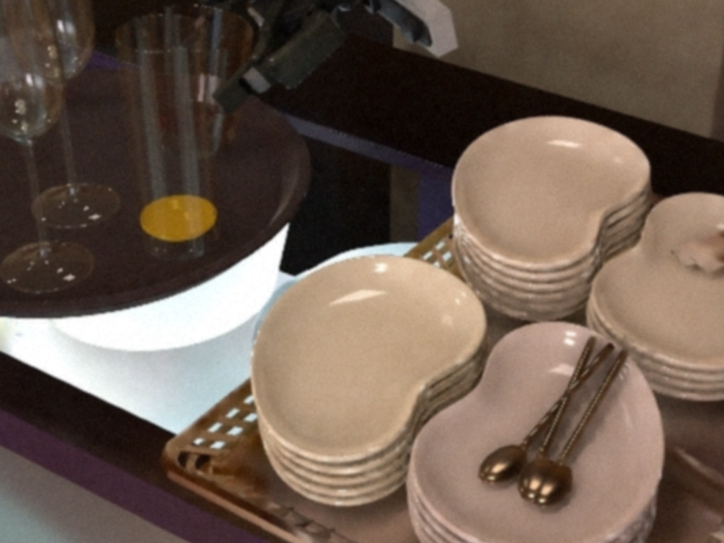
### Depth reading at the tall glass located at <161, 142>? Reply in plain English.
The estimated depth of the tall glass located at <161, 142> from the camera is 39.4 inches.

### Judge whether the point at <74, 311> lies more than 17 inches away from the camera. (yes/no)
Yes

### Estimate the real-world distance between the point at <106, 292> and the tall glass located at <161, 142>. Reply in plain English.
The distance separating the point at <106, 292> and the tall glass located at <161, 142> is roughly 4.4 inches.

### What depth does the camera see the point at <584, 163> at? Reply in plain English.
The camera is separated from the point at <584, 163> by 42.0 inches.

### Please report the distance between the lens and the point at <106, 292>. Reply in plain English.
Judging by eye, the point at <106, 292> is 40.4 inches from the camera.

